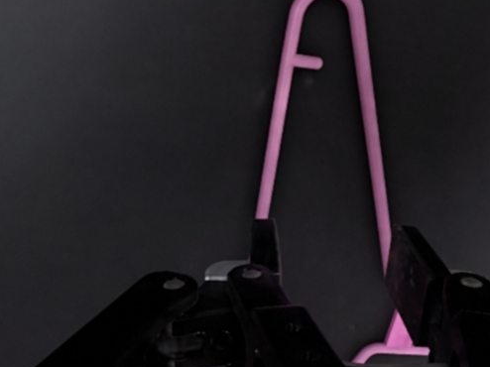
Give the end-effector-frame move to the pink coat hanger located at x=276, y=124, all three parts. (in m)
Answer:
Left by 0.011 m, then up by 0.016 m, then forward by 0.123 m.
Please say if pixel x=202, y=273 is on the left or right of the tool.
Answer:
Left.
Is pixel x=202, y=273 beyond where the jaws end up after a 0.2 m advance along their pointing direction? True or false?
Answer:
False.
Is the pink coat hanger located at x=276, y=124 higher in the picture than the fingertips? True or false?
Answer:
True.
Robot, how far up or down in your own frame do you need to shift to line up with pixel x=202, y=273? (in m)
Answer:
Down by 0.077 m.
